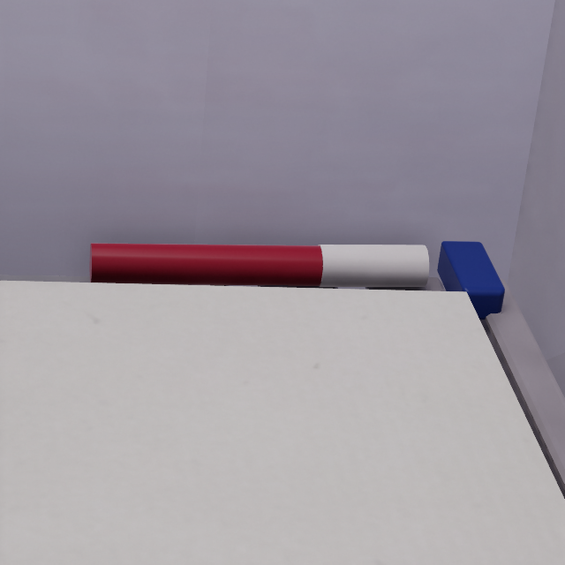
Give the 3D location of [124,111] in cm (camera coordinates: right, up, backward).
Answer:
(-4.4, 4.7, -49.0)

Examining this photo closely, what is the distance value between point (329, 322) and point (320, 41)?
0.09 m

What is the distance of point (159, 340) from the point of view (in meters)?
0.42

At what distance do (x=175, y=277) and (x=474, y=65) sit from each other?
10.6 centimetres

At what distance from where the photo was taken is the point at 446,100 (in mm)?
500

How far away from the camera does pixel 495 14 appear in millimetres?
489

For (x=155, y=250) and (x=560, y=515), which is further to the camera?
(x=155, y=250)

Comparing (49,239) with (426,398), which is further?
(49,239)

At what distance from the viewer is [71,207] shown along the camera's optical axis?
0.50m

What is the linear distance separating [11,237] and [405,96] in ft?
0.39

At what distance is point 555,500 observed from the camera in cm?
38.0

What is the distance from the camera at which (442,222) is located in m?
0.52

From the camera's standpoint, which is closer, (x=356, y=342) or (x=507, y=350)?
(x=356, y=342)

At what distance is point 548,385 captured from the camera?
445 millimetres

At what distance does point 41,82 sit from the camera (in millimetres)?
483

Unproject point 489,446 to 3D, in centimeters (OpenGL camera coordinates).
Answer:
(4.7, -3.7, -39.6)

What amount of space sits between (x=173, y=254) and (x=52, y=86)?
0.199 feet
